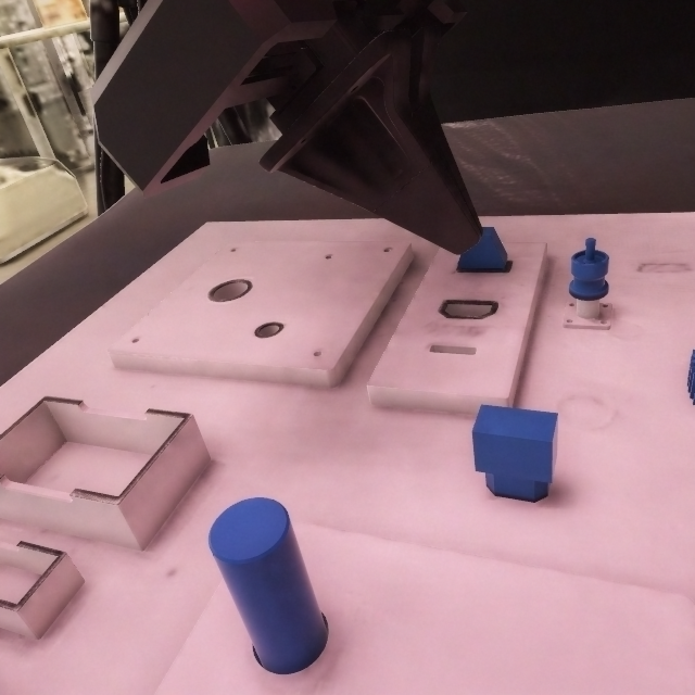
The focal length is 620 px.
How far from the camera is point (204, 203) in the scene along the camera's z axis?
0.469 meters

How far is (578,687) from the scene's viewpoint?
0.391 ft

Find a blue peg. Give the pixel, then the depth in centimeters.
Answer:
[275, 619], 12.2 centimeters

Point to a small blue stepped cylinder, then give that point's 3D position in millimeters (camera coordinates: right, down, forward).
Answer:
(593, 265), at (90, -30, 226)

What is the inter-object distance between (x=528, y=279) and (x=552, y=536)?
0.127 m

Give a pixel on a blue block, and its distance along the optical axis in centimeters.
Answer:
(510, 458), 16.6 centimeters

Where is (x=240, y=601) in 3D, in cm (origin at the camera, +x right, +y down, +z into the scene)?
(-2.1, 4.9, 12.0)

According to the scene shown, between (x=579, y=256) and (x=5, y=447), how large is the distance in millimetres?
218

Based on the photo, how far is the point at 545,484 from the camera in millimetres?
172

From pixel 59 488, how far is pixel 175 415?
0.052 m

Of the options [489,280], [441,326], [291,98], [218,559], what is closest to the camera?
[218,559]

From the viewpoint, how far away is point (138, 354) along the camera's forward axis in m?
0.266

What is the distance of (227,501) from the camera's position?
0.643 feet

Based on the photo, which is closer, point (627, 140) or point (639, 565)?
point (639, 565)

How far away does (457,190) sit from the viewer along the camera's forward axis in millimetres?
219

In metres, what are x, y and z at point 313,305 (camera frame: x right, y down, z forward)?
(-0.015, -0.019, 0.275)

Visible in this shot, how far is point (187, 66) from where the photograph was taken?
5.40 inches

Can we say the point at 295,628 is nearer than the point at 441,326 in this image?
Yes

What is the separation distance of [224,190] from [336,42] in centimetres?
32.4

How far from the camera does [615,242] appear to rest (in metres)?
0.293
